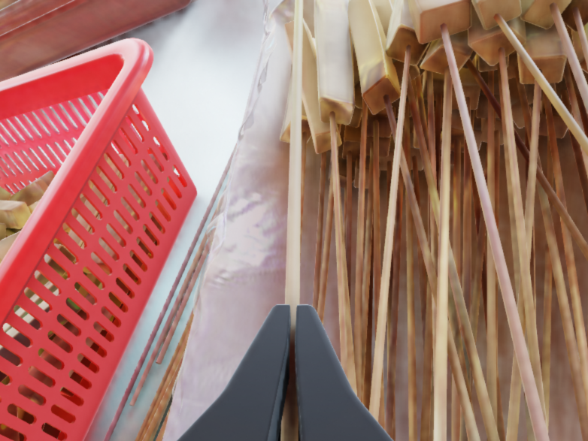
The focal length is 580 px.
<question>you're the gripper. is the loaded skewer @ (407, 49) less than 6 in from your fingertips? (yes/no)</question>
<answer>No</answer>
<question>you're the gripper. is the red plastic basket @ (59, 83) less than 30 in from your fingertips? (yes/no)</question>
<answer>Yes</answer>
